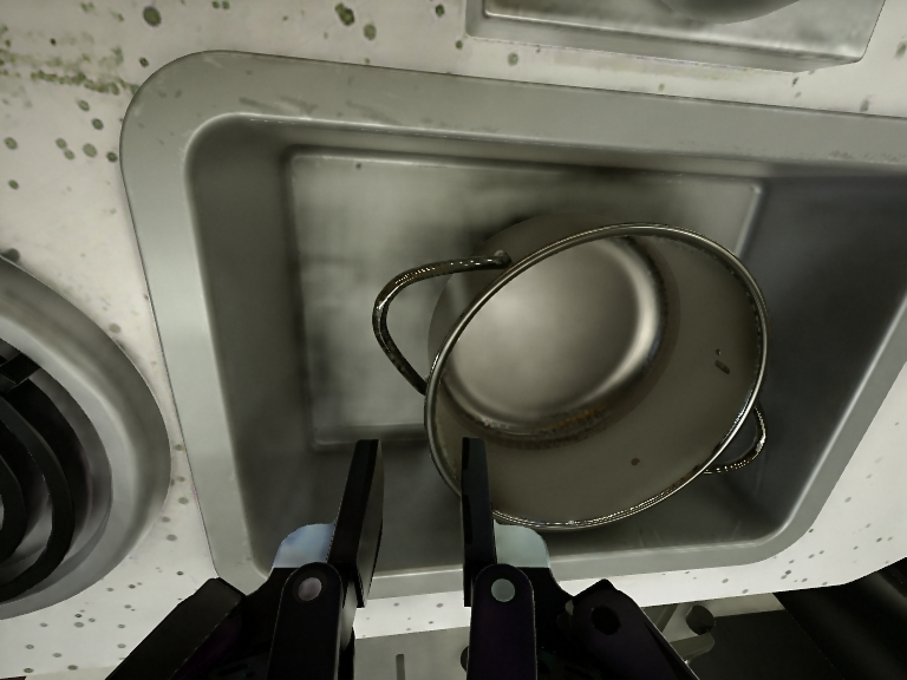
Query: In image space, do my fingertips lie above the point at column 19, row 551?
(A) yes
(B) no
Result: (A) yes
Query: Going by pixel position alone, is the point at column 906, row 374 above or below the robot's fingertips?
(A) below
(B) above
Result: (B) above
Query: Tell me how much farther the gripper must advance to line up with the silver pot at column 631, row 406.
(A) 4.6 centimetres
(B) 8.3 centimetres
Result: (B) 8.3 centimetres
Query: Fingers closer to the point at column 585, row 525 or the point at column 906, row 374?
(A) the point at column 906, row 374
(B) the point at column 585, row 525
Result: (B) the point at column 585, row 525
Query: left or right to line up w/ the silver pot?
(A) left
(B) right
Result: (B) right
